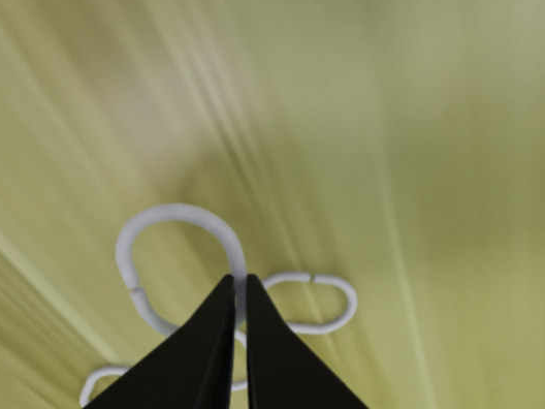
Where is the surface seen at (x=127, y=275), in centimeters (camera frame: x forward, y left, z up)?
(8.2, 4.5, -2.2)

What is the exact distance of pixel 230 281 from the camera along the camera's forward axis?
0.08m

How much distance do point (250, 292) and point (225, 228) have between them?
0.02m

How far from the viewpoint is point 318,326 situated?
15.1 centimetres

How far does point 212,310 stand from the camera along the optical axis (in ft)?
0.20

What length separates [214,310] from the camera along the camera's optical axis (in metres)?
0.06

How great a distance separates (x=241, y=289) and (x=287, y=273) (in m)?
0.05

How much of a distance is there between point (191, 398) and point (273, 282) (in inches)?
3.93

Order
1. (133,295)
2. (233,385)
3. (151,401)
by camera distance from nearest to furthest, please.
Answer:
(151,401)
(133,295)
(233,385)

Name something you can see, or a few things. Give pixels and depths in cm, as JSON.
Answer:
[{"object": "white plastic ring", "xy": [130, 272], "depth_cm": 8.2}]

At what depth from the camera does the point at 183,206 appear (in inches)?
2.96

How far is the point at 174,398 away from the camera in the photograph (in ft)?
0.12

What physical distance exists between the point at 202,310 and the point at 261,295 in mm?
16

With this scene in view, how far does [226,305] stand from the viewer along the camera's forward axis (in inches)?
2.53

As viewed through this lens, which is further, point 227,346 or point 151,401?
point 227,346

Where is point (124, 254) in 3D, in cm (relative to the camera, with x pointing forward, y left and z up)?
(7.9, 4.4, -1.5)

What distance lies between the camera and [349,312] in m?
0.15

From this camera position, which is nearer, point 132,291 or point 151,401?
point 151,401
